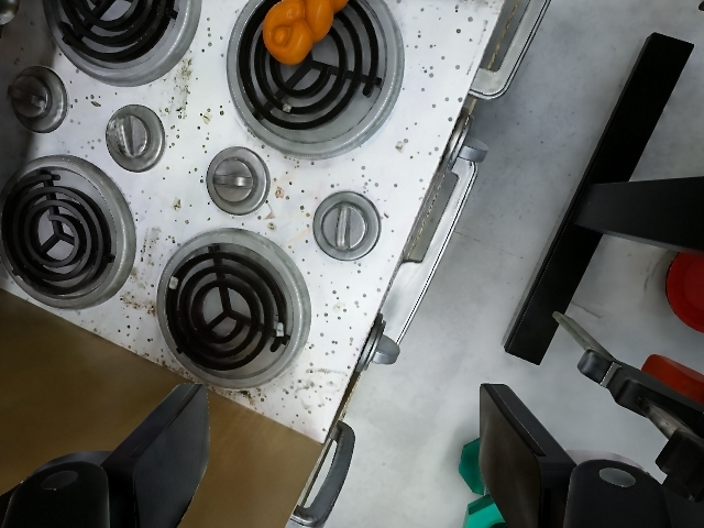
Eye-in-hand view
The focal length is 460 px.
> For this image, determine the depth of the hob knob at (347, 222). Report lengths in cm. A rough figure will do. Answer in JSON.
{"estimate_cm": 34}
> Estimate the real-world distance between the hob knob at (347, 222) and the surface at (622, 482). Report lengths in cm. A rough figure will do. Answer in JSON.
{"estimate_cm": 29}
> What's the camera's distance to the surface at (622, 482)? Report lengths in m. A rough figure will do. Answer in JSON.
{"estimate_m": 0.06}
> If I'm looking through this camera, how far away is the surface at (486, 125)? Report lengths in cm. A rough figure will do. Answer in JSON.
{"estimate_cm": 86}
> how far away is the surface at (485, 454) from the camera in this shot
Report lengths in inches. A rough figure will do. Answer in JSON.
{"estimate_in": 4}
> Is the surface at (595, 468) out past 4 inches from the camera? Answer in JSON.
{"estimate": false}
